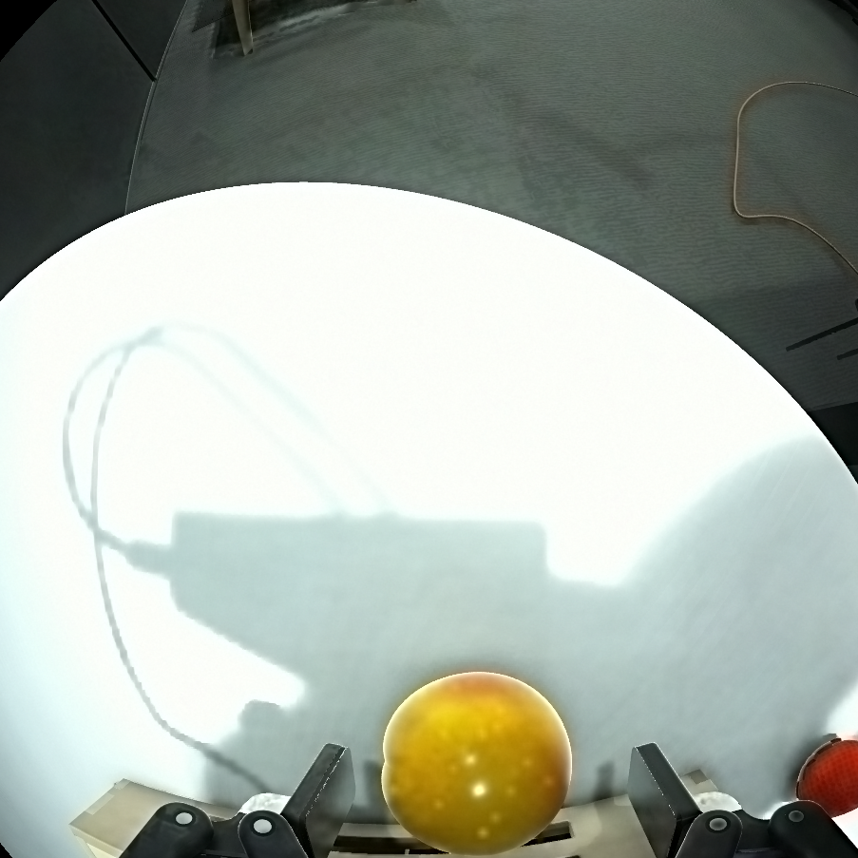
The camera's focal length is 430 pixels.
find the forward offset of the spot at (x=599, y=818) from the fingertips along the gripper's pointing direction
(Unit: centimetres)
Answer: 1.2 centimeters
need to line up on the spot at (x=256, y=730), how much each way
[A] 9.6 centimeters right / 1.7 centimeters down
[B] 9.6 centimeters left / 1.7 centimeters down
Answer: [B]
Next target the spot at (x=319, y=599): what gripper-frame move gets the fingertips there?
[A] 6.0 centimeters left / 4.6 centimeters down / 2.1 centimeters forward
[B] 6.0 centimeters right / 4.6 centimeters down / 2.1 centimeters forward
[C] 6.0 centimeters right / 4.6 centimeters up / 2.1 centimeters forward
[D] 6.0 centimeters left / 4.6 centimeters up / 2.1 centimeters forward
Answer: [D]
Determine the axial distance between the fingertips and the spot at (x=256, y=730). (Unit: centimetres)
Answer: 2.0 centimeters
How far does the spot at (x=599, y=818) sit to either side of the jaws?
[A] 4.4 centimeters left
[B] 4.4 centimeters right
Answer: [B]
